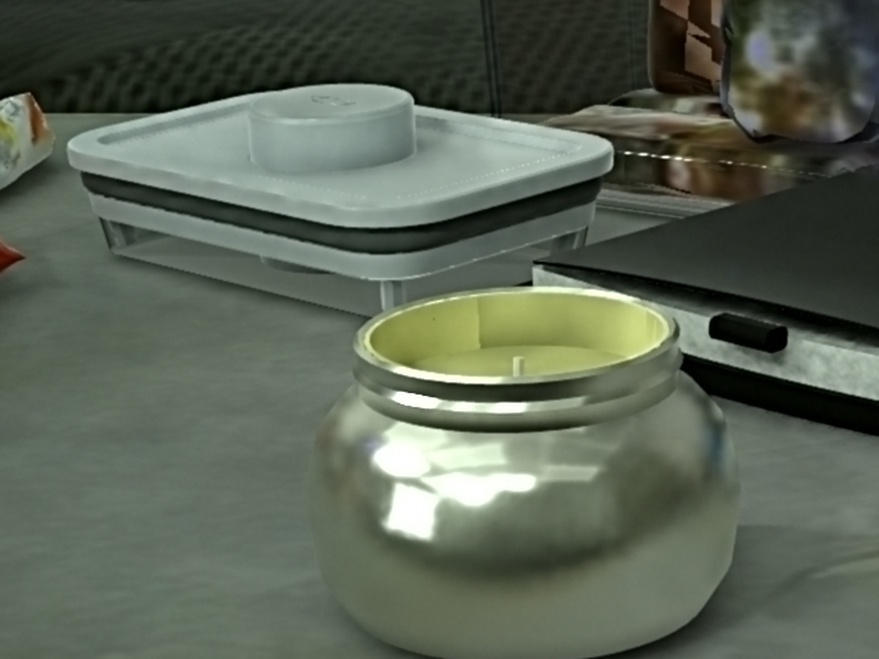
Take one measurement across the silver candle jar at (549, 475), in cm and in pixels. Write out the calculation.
Physical size ≈ 8.4 cm
Endpoints: (307, 475), (739, 475)
Size in the image = 739 - 307 = 432 px
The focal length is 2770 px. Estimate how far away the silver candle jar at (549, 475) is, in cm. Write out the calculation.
Distance = focal length * physical size / size in the image = 2770 * 8.4 / 432 = 53.9 cm
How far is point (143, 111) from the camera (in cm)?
120.1
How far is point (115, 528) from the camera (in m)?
0.626
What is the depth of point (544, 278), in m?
0.743
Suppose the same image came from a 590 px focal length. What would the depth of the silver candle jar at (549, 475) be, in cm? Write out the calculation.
Distance = focal length * physical size / size in the image = 590 * 8.4 / 432 = 11.5 cm
